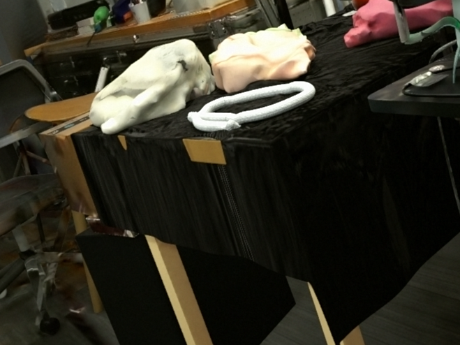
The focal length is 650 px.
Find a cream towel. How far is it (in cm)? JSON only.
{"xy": [178, 75], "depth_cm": 116.6}
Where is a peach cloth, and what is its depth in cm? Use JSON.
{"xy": [266, 49], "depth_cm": 118.2}
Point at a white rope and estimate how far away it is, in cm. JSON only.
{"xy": [209, 121], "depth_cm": 99.4}
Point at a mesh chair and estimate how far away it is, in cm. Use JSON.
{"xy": [0, 110], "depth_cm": 242.7}
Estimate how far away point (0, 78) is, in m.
2.413
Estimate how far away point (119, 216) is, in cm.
126.7
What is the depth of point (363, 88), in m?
0.935
